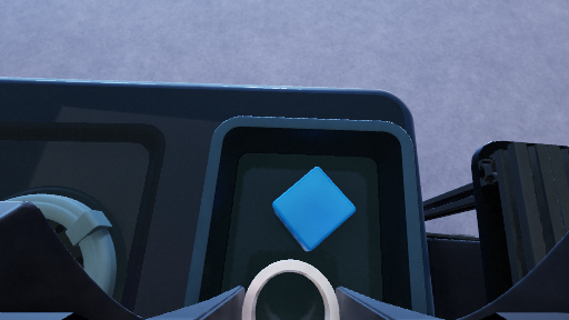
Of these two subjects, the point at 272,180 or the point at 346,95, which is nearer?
the point at 346,95

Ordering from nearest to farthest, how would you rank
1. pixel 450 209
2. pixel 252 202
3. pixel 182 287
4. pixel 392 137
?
pixel 182 287 → pixel 392 137 → pixel 252 202 → pixel 450 209

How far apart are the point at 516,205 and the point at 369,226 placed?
0.327 ft

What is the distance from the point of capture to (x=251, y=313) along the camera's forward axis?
0.377 ft

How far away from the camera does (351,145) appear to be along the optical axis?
162 mm

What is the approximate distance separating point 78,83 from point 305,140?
13.3 cm

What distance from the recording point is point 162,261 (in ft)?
0.416

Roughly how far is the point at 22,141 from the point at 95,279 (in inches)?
3.55

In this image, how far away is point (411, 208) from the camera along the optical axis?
0.131 m

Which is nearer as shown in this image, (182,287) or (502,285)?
(182,287)

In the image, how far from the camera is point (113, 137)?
14.9 cm

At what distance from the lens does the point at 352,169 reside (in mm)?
174

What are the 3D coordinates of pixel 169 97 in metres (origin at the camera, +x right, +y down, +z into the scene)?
(-0.064, -0.035, 0.154)

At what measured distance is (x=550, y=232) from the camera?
0.163m

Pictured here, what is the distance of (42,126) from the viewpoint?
150 millimetres

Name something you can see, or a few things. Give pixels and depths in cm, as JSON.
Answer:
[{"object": "blue cube", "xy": [296, 207], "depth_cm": 13.4}, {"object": "ring", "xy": [249, 297], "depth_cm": 11.7}]

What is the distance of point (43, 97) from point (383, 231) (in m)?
0.205

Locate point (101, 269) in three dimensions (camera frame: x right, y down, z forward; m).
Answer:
(-0.080, 0.048, 0.122)
